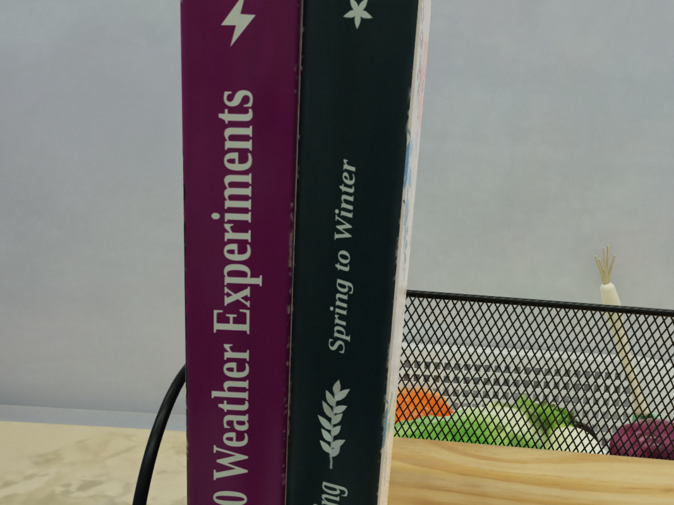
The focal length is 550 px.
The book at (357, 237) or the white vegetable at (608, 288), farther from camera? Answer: The white vegetable.
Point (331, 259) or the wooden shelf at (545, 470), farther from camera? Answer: The wooden shelf at (545, 470).
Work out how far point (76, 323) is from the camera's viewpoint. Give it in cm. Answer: 58.6 centimetres.
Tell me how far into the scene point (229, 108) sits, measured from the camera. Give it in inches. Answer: 4.6 inches.
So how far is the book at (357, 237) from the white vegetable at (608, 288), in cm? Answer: 46.5 centimetres.
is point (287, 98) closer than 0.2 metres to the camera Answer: Yes.
